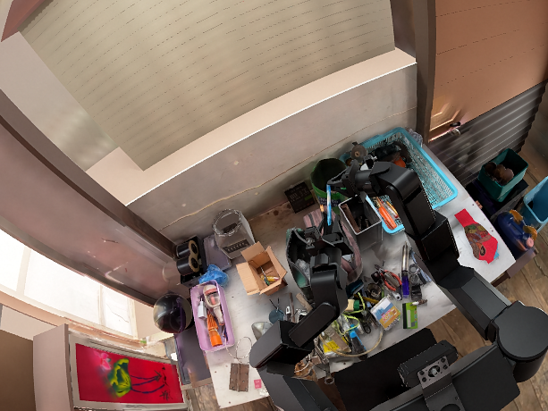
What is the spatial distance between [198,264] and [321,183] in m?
0.62

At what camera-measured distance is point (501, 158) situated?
4.311 ft

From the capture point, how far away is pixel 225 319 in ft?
3.05

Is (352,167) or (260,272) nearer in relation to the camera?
(352,167)

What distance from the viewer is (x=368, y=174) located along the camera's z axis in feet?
2.14

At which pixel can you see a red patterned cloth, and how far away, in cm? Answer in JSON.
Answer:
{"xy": [489, 248], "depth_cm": 77.8}

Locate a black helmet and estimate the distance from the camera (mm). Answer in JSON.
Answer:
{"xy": [170, 318], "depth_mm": 1273}

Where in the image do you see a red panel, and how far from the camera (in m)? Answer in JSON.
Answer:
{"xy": [132, 379], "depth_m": 1.262}

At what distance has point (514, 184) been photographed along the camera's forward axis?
1.22 m

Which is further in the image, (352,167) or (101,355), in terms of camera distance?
(101,355)

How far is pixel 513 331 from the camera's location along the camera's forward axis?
0.32m

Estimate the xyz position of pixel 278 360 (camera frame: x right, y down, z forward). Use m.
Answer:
(0.012, 0.396, 0.624)

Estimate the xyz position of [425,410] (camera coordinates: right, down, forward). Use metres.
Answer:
(0.241, 0.328, 0.304)

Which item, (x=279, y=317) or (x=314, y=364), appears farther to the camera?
(x=279, y=317)

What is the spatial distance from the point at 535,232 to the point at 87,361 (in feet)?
8.51

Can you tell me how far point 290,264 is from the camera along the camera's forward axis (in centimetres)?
89.2

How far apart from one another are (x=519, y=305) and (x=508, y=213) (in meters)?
1.27

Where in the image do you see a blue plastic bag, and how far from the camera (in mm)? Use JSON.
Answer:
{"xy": [215, 273], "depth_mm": 1016}

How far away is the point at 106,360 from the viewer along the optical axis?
1.17 m

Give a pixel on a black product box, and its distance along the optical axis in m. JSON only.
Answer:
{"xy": [296, 197], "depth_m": 1.096}

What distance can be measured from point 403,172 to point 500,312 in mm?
375

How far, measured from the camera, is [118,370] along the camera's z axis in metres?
1.21
